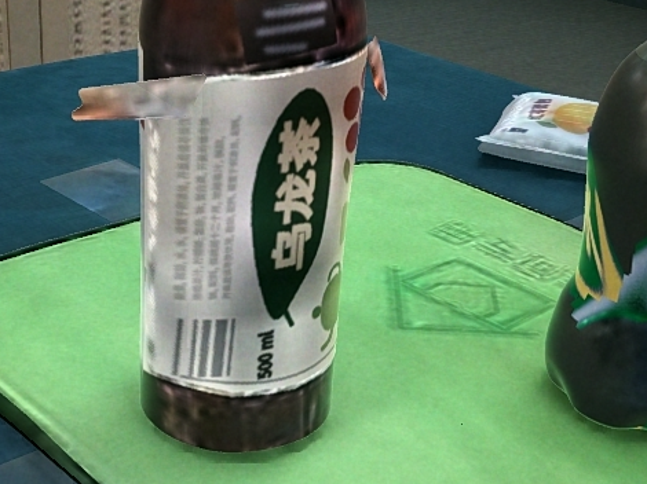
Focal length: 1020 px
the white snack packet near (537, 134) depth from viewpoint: 58.3 cm
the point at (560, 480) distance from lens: 33.1 cm
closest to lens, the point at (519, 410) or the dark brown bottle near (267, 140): the dark brown bottle near (267, 140)
